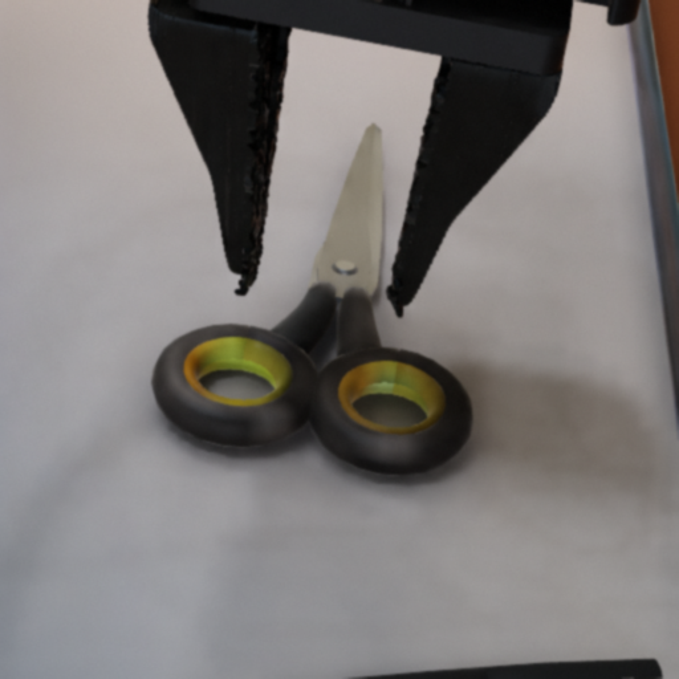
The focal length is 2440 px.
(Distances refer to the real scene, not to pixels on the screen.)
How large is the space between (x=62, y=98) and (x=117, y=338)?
11.9 centimetres

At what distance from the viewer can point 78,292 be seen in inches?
22.56

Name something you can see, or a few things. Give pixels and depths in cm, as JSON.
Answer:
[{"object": "scissors", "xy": [316, 395], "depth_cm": 53.3}]

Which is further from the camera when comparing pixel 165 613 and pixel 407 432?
pixel 407 432

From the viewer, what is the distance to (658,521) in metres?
0.524

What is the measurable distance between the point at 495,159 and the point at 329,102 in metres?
0.207

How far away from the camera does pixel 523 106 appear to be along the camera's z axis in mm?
457

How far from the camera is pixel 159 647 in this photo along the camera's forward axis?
46.8 centimetres

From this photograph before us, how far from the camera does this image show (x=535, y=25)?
451 mm

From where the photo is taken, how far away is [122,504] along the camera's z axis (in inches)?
19.88

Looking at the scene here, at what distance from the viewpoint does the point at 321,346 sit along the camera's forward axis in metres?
0.566

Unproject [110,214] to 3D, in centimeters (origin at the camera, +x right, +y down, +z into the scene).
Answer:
(-5.7, -3.1, 60.6)

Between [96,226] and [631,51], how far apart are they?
19.9cm

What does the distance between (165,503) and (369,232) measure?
4.93 inches

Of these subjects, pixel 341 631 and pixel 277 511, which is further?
pixel 277 511

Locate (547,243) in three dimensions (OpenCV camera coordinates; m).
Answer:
(0.053, -0.024, 0.621)

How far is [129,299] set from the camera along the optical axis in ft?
1.881

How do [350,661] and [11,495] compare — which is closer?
[350,661]
